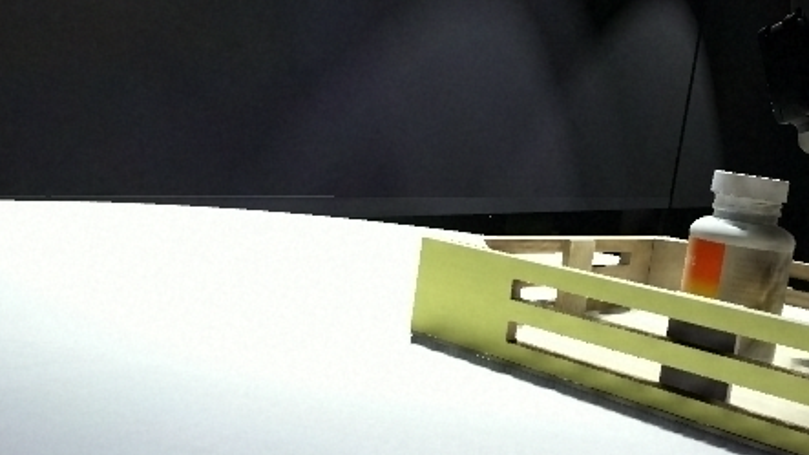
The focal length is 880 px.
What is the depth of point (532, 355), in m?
0.406
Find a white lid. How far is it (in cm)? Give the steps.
Position in the image: (773, 189)
Edge pixels: (712, 180), (787, 192)
Span in the image = √((787 - 712)² + (192 - 180)²) = 76 px
Physical span ≈ 3.9 cm
Depth = focal length × physical span / span in the image = 880 × 3.9 / 76 = 45.2 cm
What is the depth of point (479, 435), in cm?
31.2
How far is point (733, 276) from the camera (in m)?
0.462
